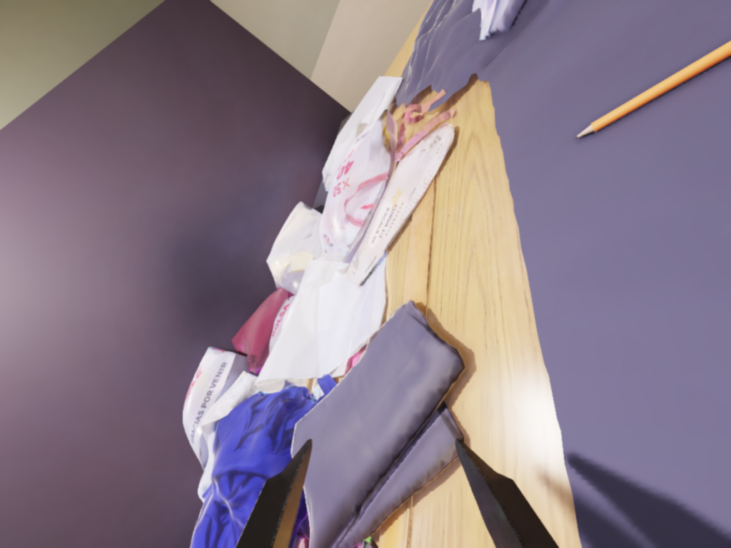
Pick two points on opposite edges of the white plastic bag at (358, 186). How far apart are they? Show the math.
Real size ≈ 42.2 cm
Endpoints: (326, 256), (391, 115)
Size in pixels = √((391 − 326)² + (256 − 115)²) = 155 px
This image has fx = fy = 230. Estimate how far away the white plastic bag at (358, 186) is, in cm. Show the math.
Distance from the camera = focal length × real size ÷ size in pixels = 230 × 42.2 ÷ 155 = 62.6 cm
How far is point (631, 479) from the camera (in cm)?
12.8
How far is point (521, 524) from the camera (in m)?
0.087
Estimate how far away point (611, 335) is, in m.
0.155
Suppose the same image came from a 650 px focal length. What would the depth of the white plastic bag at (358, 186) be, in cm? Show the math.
Distance from the camera = focal length × real size ÷ size in pixels = 650 × 42.2 ÷ 155 = 177.0 cm
